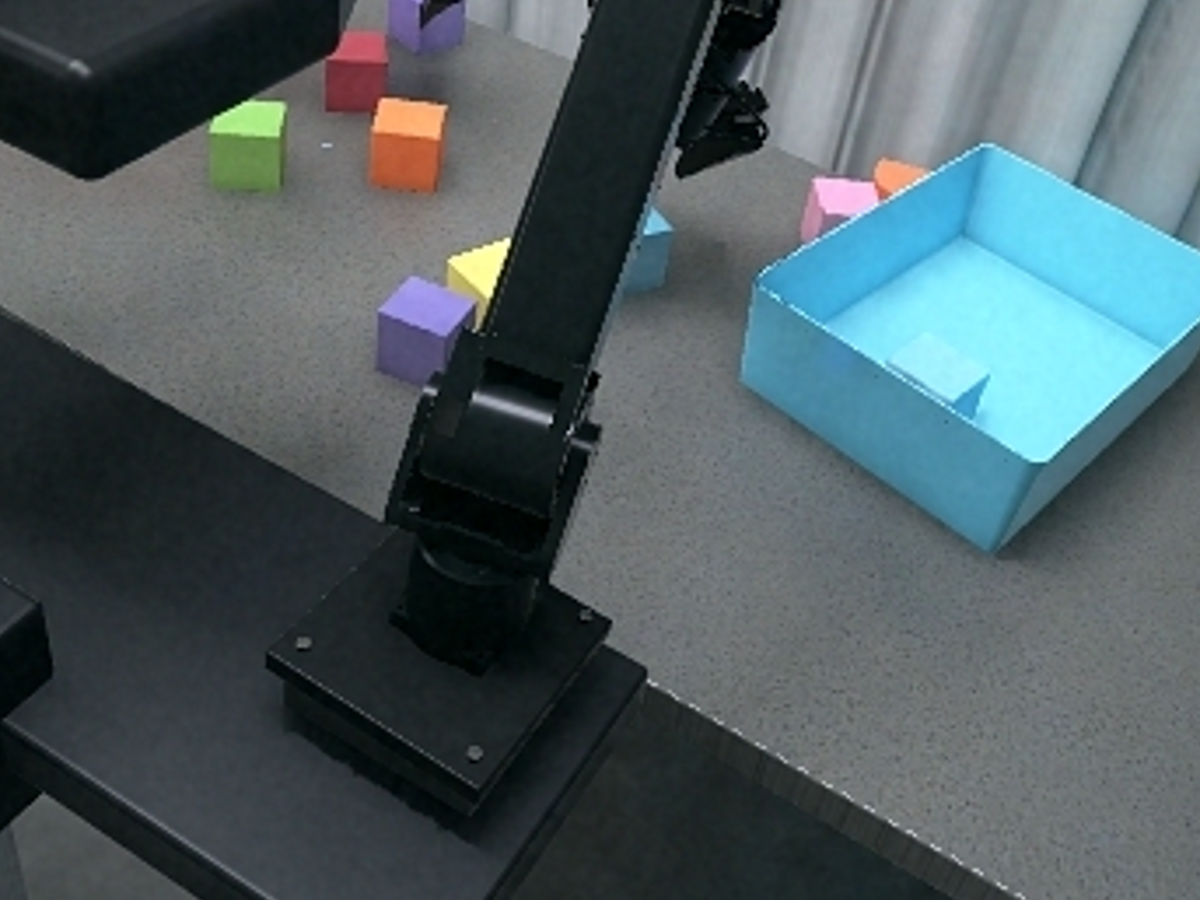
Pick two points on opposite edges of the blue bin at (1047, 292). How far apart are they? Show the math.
True size ≈ 26.3 cm
Endpoints: (840, 224), (1129, 424)
Size in pixels = √((1129 − 840)² + (424 − 224)²) = 351 px
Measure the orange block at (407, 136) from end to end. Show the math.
True size ≈ 7.6 cm
Endpoints: (404, 188), (410, 101)
Size in pixels = √((410 − 404)² + (188 − 101)²) = 87 px
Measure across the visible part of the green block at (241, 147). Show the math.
True size ≈ 6.2 cm
Endpoints: (210, 147), (286, 147)
Size in pixels = 286 − 210 = 76 px
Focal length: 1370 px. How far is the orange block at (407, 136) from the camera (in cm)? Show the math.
Distance = focal length × true size / size in pixels = 1370 × 7.6 / 87 = 119.7 cm
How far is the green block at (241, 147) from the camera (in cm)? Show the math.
Distance = focal length × true size / size in pixels = 1370 × 6.2 / 76 = 111.8 cm
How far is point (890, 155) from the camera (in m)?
1.31
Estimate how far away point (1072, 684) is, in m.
0.87
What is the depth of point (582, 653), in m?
0.67
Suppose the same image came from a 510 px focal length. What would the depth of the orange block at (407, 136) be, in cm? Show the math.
Distance = focal length × true size / size in pixels = 510 × 7.6 / 87 = 44.6 cm
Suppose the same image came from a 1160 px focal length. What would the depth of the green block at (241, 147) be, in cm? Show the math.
Distance = focal length × true size / size in pixels = 1160 × 6.2 / 76 = 94.6 cm
